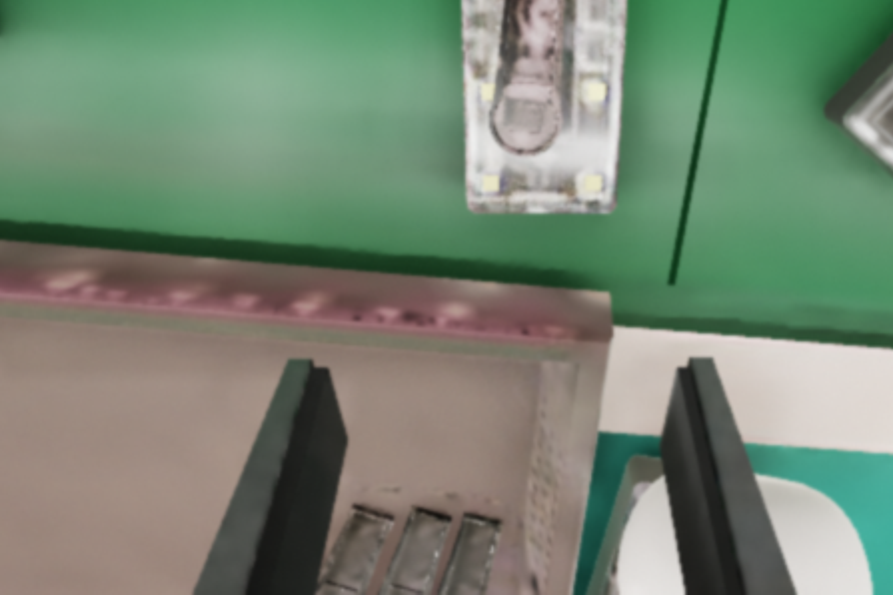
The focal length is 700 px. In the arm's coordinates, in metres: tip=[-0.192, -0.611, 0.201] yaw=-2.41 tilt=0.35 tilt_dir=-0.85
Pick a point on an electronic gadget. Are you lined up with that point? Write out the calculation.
Electronic gadget: at (586, 66)
Going straight down, the gripper lands at: (507, 220)
Offset right in the picture ≈ 0.021 m
Offset up in the picture ≈ 0.051 m
Picture right, in the arm's axes = (cos(yaw), sin(yaw)) = (cos(-2.41), sin(-2.41)) = (-0.744, -0.668)
Picture up, in the arm's axes = (-sin(yaw), cos(yaw)) = (0.668, -0.744)
Move = offset right × picture right + offset up × picture up = 0.021 × (-0.744, -0.668) + 0.051 × (0.668, -0.744) = (0.018, -0.052) m
Target = tip + move = (-0.192, -0.611) + (0.018, -0.052) = (-0.174, -0.663) m
Distance to move = √(0.018² + (-0.052)²) = 0.055 m
Lined up (within 0.02 m)? 0.055 ≥ 0.02, so no
